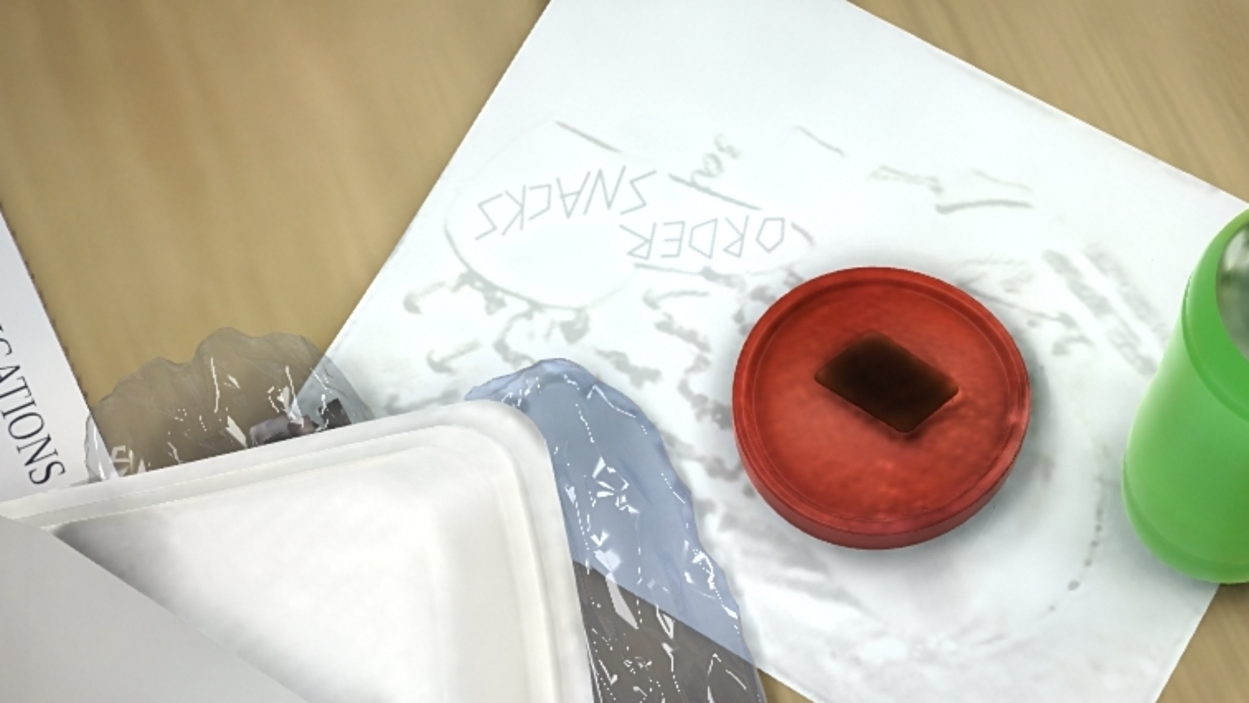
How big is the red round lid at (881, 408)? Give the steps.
Physical span ≈ 9.2 cm
Edge pixels: (732, 408), (1030, 408)
Apparent span = 1030 − 732 = 298 px
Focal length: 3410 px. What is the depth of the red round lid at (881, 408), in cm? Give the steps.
Distance = focal length × physical span ÷ apparent span = 3410 × 9.2 ÷ 298 = 105.3 cm
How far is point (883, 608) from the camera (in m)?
1.052
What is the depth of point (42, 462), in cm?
106.2
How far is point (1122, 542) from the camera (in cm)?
106.1
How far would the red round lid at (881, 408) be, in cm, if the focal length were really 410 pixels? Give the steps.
Distance = focal length × physical span ÷ apparent span = 410 × 9.2 ÷ 298 = 12.7 cm
